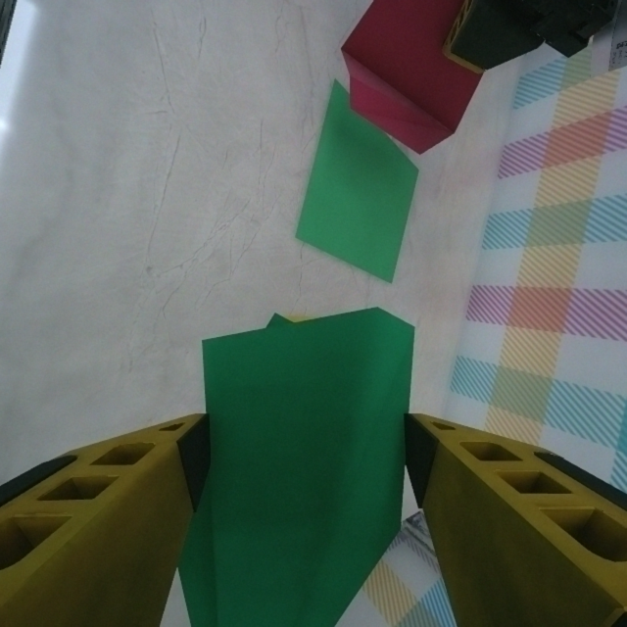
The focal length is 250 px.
Query: how far away is point (596, 104) from point (113, 298)
I need it in m.
Result: approximately 0.877 m
Query: how far away is point (265, 472) from point (395, 526)
I need it in m.
Result: approximately 0.049 m
Query: how far away is point (248, 589) from point (518, 144)
I need it in m.
Result: approximately 0.867 m
